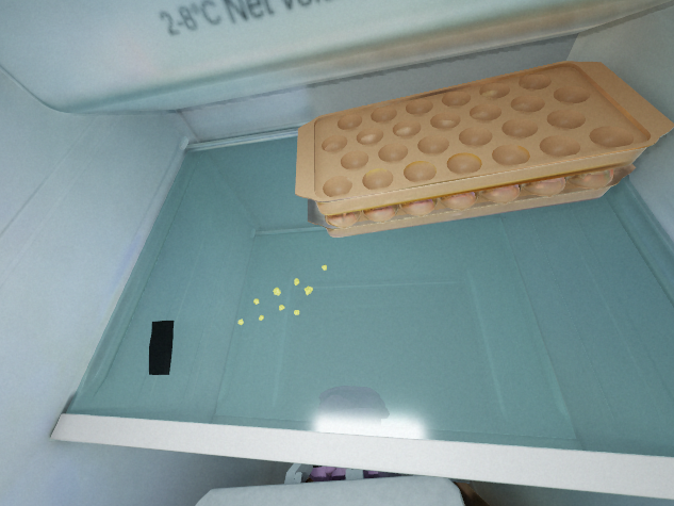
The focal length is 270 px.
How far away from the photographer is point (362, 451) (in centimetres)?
16.2

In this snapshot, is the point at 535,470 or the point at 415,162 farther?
the point at 415,162

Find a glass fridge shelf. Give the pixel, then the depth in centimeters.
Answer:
[439,345], 18.6 centimeters

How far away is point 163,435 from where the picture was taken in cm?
18.5

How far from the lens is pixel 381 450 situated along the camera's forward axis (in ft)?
0.53

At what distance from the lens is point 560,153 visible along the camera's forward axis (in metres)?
0.20

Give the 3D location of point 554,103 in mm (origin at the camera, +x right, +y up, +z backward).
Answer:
(165, 115, -214)

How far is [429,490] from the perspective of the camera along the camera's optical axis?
0.20 metres

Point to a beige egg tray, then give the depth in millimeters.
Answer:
(316, 217), 240 millimeters

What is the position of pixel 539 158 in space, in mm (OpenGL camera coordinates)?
(137, 65, -190)

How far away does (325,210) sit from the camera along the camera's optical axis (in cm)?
21.4

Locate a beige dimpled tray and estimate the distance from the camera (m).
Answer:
(516, 127), 0.218 m

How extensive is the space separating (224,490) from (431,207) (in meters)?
0.28

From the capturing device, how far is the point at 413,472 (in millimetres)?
154

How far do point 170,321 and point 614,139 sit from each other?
35.9 centimetres

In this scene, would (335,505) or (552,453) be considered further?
(335,505)

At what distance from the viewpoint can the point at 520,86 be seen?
0.762 ft

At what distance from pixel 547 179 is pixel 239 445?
276 millimetres

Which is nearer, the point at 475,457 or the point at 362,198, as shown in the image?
the point at 475,457

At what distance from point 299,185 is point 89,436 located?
0.24 meters
